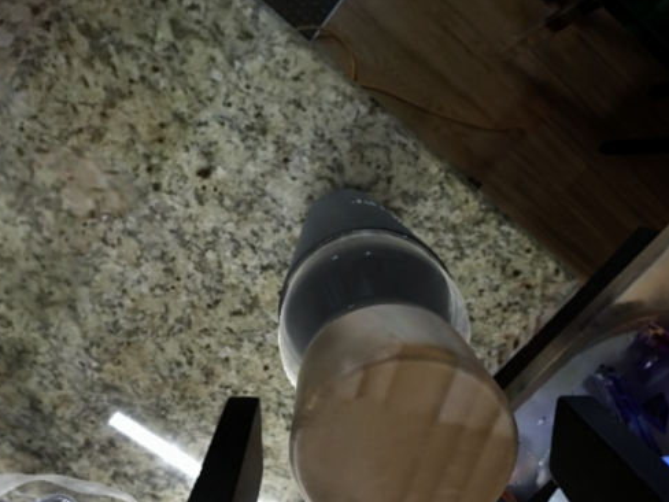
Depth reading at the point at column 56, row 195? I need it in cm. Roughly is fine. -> That's 28 cm.
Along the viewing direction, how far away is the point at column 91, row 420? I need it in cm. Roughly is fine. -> Its depth is about 34 cm.
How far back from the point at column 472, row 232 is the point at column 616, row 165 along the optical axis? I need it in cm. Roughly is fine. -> Close to 90 cm.
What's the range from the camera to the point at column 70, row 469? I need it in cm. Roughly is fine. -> It's about 36 cm away.
